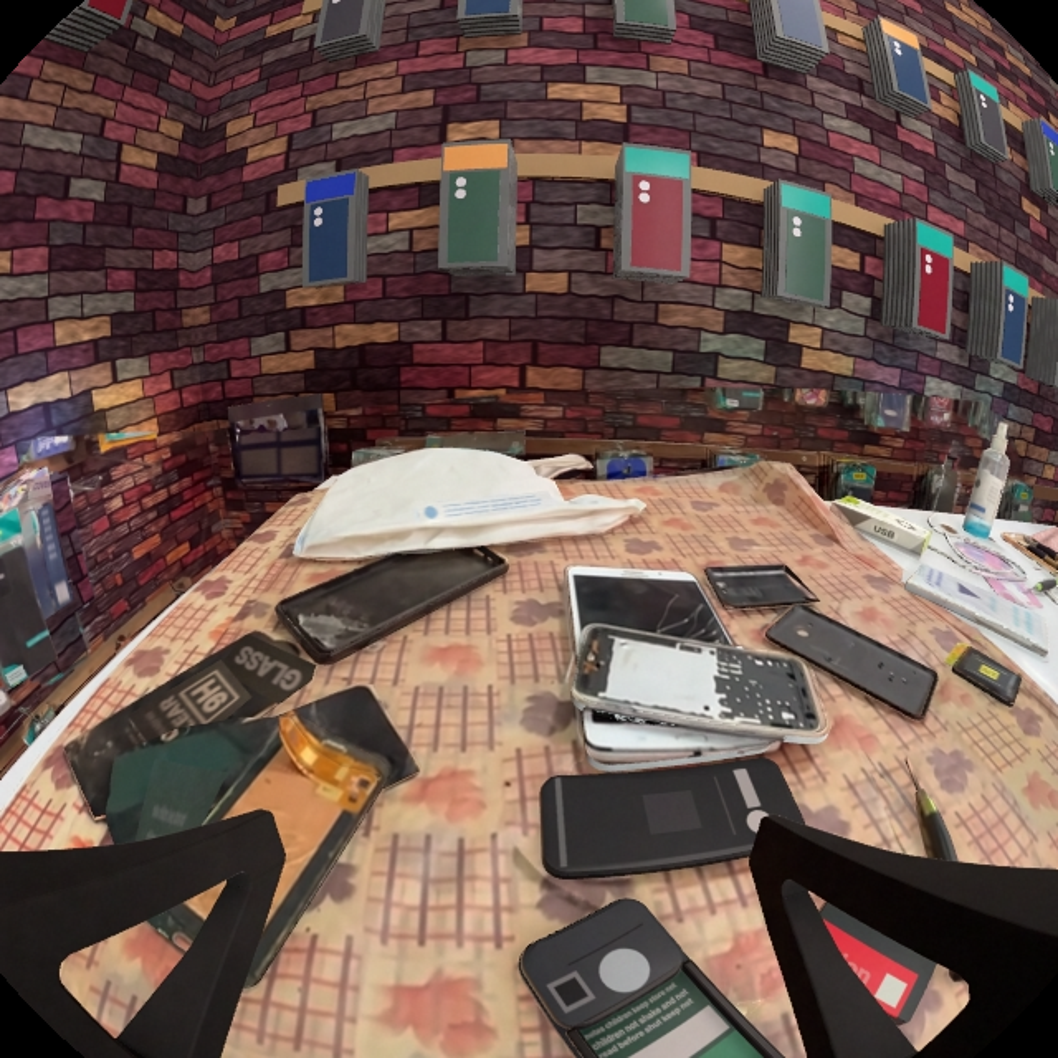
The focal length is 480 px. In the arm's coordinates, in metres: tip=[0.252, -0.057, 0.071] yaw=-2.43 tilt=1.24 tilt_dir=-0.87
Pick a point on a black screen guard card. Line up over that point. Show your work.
Black screen guard card: at (204, 696)
Spot straight below the gripper: (514, 970)
Error right in the picture ~ -0.189 m
Error up in the picture ~ 0.124 m
Picture right, in the arm's axes = (cos(yaw), sin(yaw)) = (cos(-2.43), sin(-2.43)) = (-0.757, -0.653)
Picture up, in the arm's axes = (-sin(yaw), cos(yaw)) = (0.653, -0.757)
Move = error right * picture right + error up * picture up = -0.189 * (-0.757, -0.653) + 0.124 * (0.653, -0.757) = (0.224, 0.030) m
Target = tip + move = (0.252, -0.057) + (0.224, 0.030) = (0.476, -0.027) m
Length of the move = sqrt(0.224**2 + 0.030**2) = 0.226 m
Lined up to begin with (within 0.02 m)? 0.226 >= 0.02, so no
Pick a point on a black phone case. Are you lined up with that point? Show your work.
Black phone case: at (341, 607)
Spot straight below the gripper: (514, 970)
Error right in the picture ~ -0.131 m
Error up in the picture ~ 0.232 m
Picture right, in the arm's axes = (cos(yaw), sin(yaw)) = (cos(-2.43), sin(-2.43)) = (-0.757, -0.653)
Picture up, in the arm's axes = (-sin(yaw), cos(yaw)) = (0.653, -0.757)
Move = error right * picture right + error up * picture up = -0.131 * (-0.757, -0.653) + 0.232 * (0.653, -0.757) = (0.251, -0.090) m
Target = tip + move = (0.252, -0.057) + (0.251, -0.090) = (0.503, -0.147) m
Length of the move = sqrt(0.251**2 + (-0.090)**2) = 0.267 m
Lined up (within 0.02 m)? 0.267 >= 0.02, so no
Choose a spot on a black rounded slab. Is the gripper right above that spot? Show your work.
Black rounded slab: at (572, 814)
Spot straight below the gripper: (514, 970)
Error right in the picture ~ 0.024 m
Error up in the picture ~ 0.069 m
Picture right, in the arm's axes = (cos(yaw), sin(yaw)) = (cos(-2.43), sin(-2.43)) = (-0.757, -0.653)
Picture up, in the arm's axes = (-sin(yaw), cos(yaw)) = (0.653, -0.757)
Move = error right * picture right + error up * picture up = 0.024 * (-0.757, -0.653) + 0.069 * (0.653, -0.757) = (0.027, -0.068) m
Target = tip + move = (0.252, -0.057) + (0.027, -0.068) = (0.279, -0.125) m
Length of the move = sqrt(0.027**2 + (-0.068)**2) = 0.073 m
Lined up (within 0.02 m)? 0.073 >= 0.02, so no
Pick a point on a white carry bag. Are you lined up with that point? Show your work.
White carry bag: at (496, 503)
Spot straight below the gripper: (514, 970)
Error right in the picture ~ -0.025 m
Error up in the picture ~ 0.390 m
Picture right, in the arm's axes = (cos(yaw), sin(yaw)) = (cos(-2.43), sin(-2.43)) = (-0.757, -0.653)
Picture up, in the arm's axes = (-sin(yaw), cos(yaw)) = (0.653, -0.757)
Move = error right * picture right + error up * picture up = -0.025 * (-0.757, -0.653) + 0.390 * (0.653, -0.757) = (0.274, -0.279) m
Target = tip + move = (0.252, -0.057) + (0.274, -0.279) = (0.526, -0.336) m
Length of the move = sqrt(0.274**2 + (-0.279)**2) = 0.391 m
Lined up (within 0.02 m)? 0.391 >= 0.02, so no
